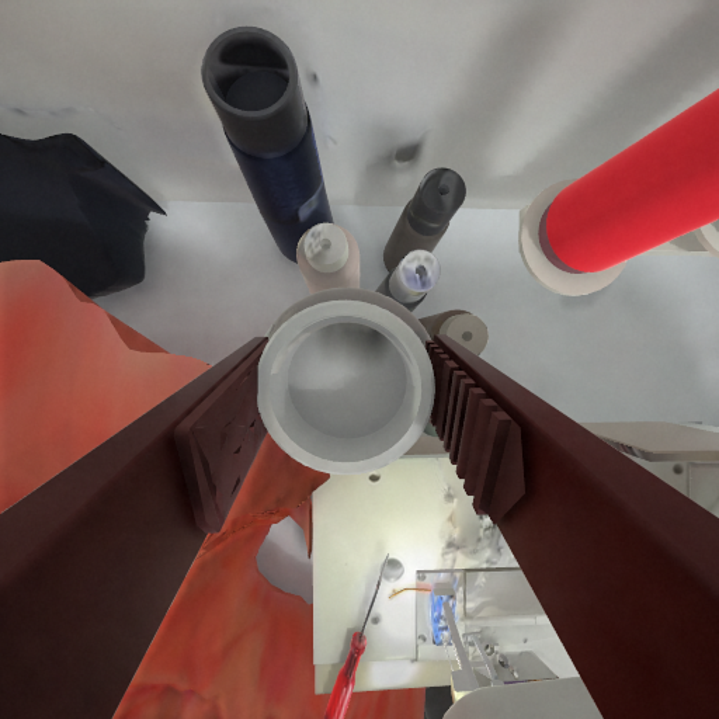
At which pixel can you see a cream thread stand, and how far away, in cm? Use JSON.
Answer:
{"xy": [531, 261], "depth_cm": 16.0}

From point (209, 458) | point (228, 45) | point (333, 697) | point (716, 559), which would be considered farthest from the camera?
point (333, 697)

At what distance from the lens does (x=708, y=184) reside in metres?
0.091

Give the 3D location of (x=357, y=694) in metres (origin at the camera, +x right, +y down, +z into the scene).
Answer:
(-0.002, 0.320, 0.246)

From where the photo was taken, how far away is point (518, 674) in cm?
20.1

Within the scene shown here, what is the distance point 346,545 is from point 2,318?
244 millimetres

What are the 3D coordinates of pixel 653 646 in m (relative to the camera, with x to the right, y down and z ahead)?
(0.024, 0.024, 0.021)

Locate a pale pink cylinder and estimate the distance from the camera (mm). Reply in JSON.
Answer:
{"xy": [340, 260], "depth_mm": 170}

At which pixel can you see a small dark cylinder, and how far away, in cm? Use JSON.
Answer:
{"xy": [424, 207], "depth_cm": 17.4}

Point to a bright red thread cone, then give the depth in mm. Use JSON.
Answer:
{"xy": [635, 218], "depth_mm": 112}

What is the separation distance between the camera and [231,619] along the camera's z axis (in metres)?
0.226

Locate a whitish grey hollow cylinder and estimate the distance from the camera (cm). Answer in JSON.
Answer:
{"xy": [347, 405], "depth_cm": 7.8}

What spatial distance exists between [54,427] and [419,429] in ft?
0.594

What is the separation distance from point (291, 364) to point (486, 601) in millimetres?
248

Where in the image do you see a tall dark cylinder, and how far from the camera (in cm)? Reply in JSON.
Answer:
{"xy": [238, 80], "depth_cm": 13.6}

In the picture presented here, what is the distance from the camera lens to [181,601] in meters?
0.208

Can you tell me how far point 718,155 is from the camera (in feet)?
0.281

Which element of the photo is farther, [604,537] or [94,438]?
[94,438]

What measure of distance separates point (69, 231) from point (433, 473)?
0.348 metres

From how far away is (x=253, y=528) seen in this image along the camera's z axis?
0.248 metres

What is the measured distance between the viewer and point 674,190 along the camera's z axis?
98 mm

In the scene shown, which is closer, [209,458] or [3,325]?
[209,458]

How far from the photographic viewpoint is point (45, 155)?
0.175 m
